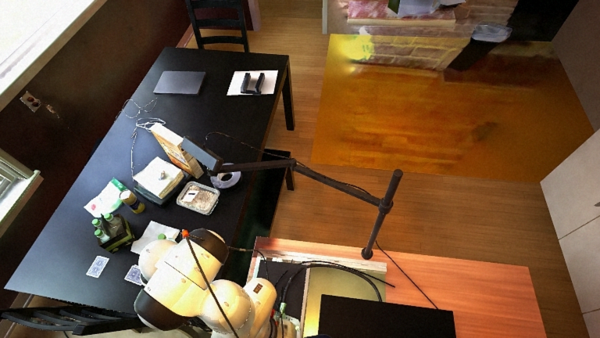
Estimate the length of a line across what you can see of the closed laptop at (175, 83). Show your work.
Actual size: about 30.6 cm
Edges: (157, 83), (202, 83)
Size in the image = 202 - 157 = 45 px
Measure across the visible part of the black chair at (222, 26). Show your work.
Actual size: about 40.9 cm
Edges: (192, 26), (246, 26)
Size in the image = 246 - 192 = 54 px
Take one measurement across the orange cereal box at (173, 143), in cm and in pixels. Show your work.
Actual size: about 33.0 cm
Edges: (159, 123), (197, 178)
Size in the image = sqrt((197 - 159)^2 + (178 - 123)^2) = 67 px
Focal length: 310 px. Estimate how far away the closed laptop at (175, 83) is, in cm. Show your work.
Depth = focal length * actual size / size in the image = 310 * 30.6 / 45 = 210.8 cm
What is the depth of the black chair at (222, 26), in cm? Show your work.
Depth = focal length * actual size / size in the image = 310 * 40.9 / 54 = 234.8 cm
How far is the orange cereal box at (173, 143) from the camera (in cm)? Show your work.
Depth = focal length * actual size / size in the image = 310 * 33.0 / 67 = 152.7 cm
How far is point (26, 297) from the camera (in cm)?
205.5
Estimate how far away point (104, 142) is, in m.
1.822
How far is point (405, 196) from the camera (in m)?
2.345
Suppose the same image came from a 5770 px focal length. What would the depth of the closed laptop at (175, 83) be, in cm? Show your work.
Depth = focal length * actual size / size in the image = 5770 * 30.6 / 45 = 3923.6 cm
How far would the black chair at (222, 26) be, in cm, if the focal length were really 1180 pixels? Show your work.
Depth = focal length * actual size / size in the image = 1180 * 40.9 / 54 = 893.7 cm
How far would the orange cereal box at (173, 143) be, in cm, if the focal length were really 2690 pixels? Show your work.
Depth = focal length * actual size / size in the image = 2690 * 33.0 / 67 = 1324.9 cm
